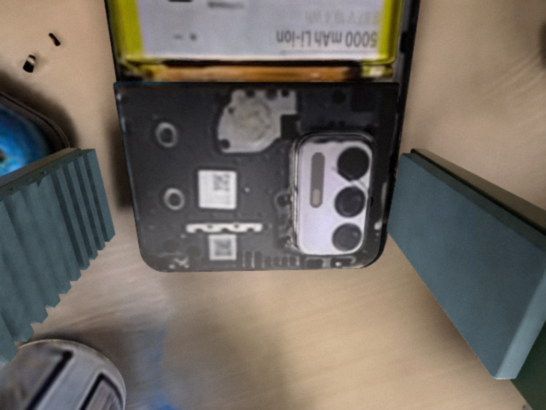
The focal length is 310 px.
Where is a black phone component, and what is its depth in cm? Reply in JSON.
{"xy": [326, 166], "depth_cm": 7.8}
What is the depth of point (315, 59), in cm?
7.4
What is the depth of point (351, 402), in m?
0.124
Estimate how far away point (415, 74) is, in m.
0.084
